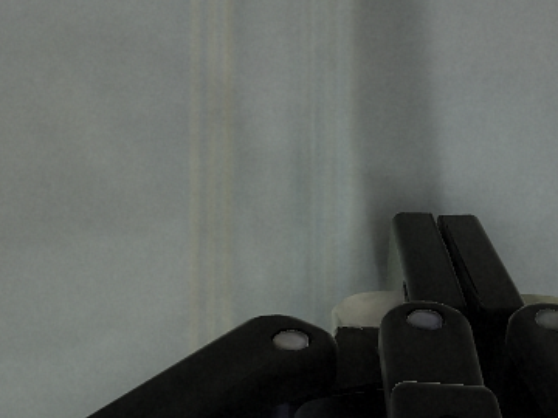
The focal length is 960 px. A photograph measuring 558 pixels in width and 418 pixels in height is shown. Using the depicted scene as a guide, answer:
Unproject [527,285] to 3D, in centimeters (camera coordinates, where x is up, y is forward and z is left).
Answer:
(-1.5, 18.5, -4.8)

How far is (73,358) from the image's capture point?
0.156 meters

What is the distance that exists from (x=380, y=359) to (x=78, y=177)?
0.062m

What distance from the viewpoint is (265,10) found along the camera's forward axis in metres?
0.175

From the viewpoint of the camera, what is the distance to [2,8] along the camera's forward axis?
0.156m

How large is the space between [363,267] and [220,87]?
41mm

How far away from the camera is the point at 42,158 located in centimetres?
15.6

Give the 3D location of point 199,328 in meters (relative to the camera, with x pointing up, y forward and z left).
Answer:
(-0.021, 0.164, 0.014)

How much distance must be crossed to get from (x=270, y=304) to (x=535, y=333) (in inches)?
2.34

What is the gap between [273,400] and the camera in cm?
11.3

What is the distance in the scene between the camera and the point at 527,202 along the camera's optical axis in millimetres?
186

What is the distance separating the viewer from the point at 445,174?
180 mm

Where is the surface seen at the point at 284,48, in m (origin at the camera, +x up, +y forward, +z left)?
(0.029, 0.176, -0.001)

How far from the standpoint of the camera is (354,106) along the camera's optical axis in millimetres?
175

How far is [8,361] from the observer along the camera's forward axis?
0.152 meters
